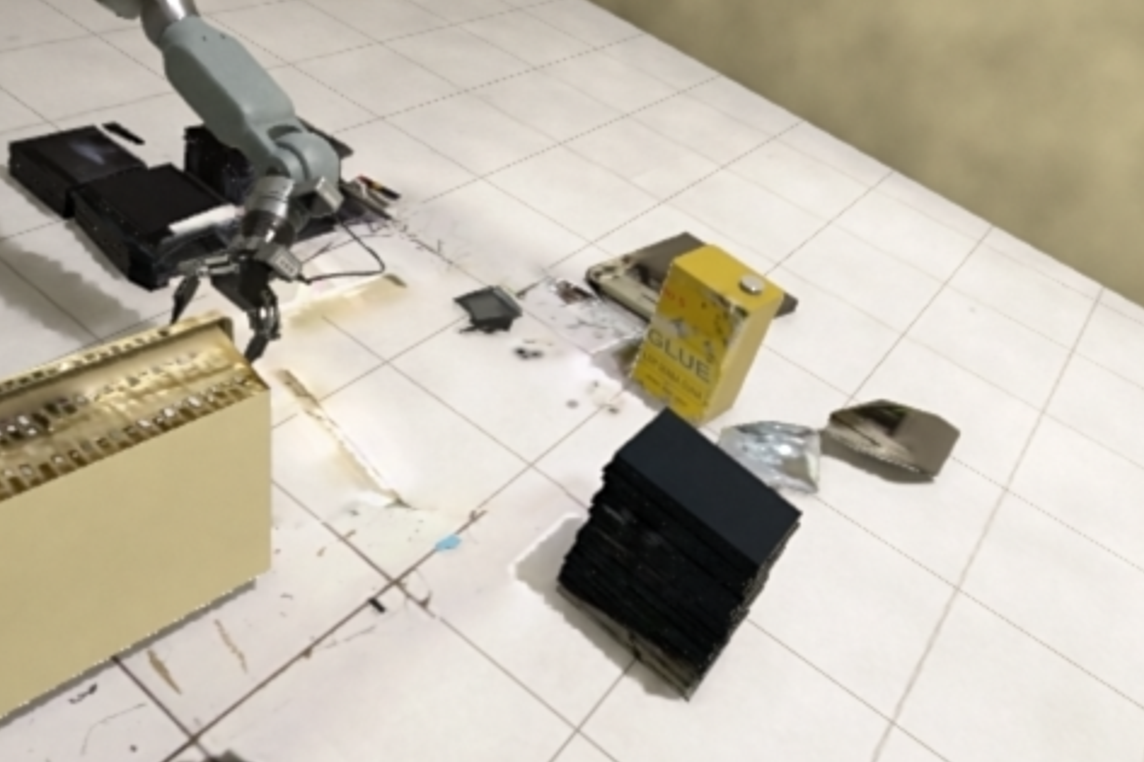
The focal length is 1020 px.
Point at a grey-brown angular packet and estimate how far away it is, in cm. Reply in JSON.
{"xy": [891, 443], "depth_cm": 169.9}
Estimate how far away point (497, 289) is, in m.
1.887
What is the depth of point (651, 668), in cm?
129.0
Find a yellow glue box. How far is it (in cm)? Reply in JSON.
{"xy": [702, 303], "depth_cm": 160.8}
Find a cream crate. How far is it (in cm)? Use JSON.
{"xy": [47, 581], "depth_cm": 99.5}
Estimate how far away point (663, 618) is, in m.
1.256
